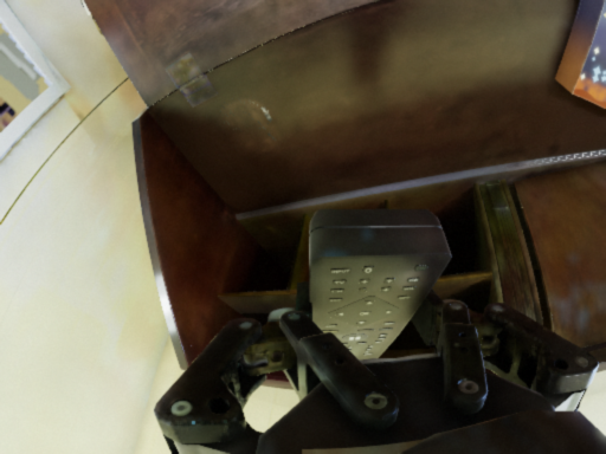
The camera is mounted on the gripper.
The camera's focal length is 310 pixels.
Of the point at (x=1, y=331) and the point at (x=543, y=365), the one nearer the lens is the point at (x=543, y=365).
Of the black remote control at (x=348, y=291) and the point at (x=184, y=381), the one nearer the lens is the point at (x=184, y=381).
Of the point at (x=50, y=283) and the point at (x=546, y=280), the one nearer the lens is the point at (x=546, y=280).
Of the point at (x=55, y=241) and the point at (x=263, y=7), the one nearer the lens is the point at (x=263, y=7).
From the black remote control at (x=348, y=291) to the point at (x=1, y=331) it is 720 millimetres.
